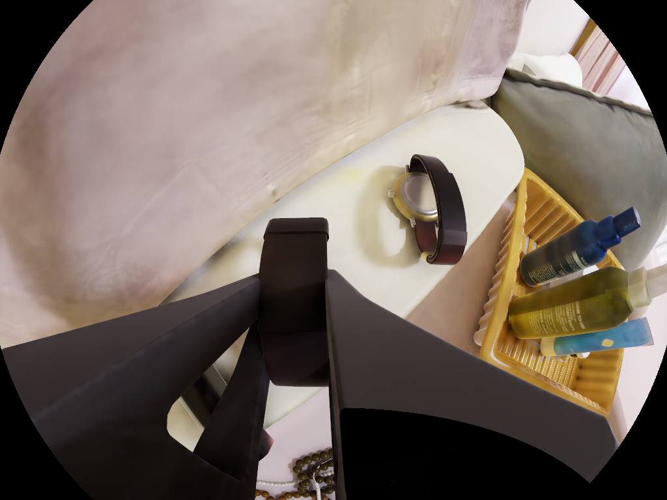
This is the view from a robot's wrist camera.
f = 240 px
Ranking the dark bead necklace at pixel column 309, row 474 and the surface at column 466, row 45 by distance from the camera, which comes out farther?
The dark bead necklace at pixel column 309, row 474 is deeper.
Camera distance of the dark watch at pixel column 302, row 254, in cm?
Looks like 6.2 centimetres.
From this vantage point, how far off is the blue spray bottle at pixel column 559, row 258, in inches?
The depth is 6.1 inches.
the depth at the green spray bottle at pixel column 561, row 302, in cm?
Roughly 12.6 centimetres.
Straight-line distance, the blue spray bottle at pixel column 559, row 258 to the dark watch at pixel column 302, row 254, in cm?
24.0 centimetres
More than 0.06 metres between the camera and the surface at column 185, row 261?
yep
